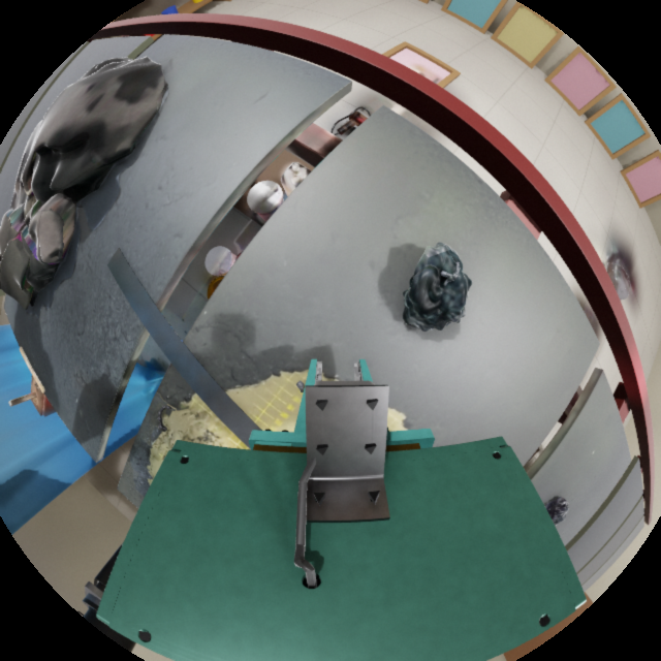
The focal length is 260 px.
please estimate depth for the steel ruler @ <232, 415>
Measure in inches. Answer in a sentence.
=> The distance from the camera to the steel ruler @ <232, 415> is 8.8 inches.
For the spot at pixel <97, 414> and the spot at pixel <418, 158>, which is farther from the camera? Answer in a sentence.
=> In this photo, of the spot at pixel <97, 414> and the spot at pixel <418, 158>, the more distant one is the spot at pixel <97, 414>.
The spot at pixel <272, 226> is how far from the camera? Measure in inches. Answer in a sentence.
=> The depth of the spot at pixel <272, 226> is 8.2 inches.
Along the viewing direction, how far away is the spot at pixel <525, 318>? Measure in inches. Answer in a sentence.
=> The distance between the lens and the spot at pixel <525, 318> is 8.5 inches.
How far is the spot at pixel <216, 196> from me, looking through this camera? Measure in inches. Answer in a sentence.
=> The depth of the spot at pixel <216, 196> is 8.1 inches.
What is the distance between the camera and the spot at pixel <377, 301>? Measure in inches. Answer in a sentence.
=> The spot at pixel <377, 301> has a depth from the camera of 8.4 inches.
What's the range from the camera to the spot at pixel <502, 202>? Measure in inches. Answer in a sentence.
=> The estimated depth of the spot at pixel <502, 202> from the camera is 8.0 inches.
